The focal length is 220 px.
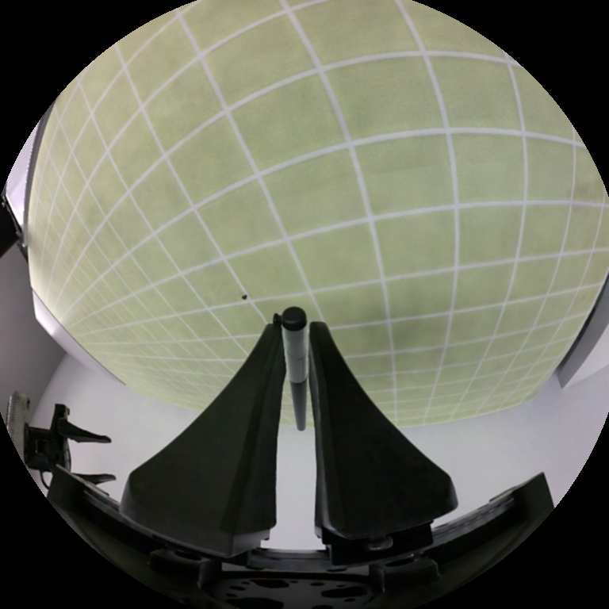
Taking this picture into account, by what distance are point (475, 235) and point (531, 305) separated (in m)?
0.095

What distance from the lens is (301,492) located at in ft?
0.974

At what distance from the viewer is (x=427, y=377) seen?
197mm

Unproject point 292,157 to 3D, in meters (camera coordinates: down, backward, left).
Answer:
(-0.069, -0.089, 0.006)

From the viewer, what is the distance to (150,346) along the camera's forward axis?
280 millimetres

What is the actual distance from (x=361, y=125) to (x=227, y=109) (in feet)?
0.209

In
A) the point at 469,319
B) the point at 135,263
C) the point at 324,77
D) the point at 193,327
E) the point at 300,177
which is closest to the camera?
the point at 324,77

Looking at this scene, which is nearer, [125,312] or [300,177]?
[300,177]

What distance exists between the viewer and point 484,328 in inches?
5.40

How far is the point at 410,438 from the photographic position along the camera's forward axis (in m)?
0.305

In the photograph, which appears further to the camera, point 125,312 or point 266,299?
point 125,312

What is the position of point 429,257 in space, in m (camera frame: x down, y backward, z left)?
(-0.027, -0.110, -0.071)

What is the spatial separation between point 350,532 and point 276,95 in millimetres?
132

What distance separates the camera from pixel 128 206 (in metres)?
0.117

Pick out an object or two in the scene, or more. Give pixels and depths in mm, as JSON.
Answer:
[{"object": "clear pen cap", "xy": [296, 333], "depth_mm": 79}]

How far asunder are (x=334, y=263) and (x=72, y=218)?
0.269 meters

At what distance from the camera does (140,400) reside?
644 millimetres

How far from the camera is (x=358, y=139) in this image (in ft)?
0.254
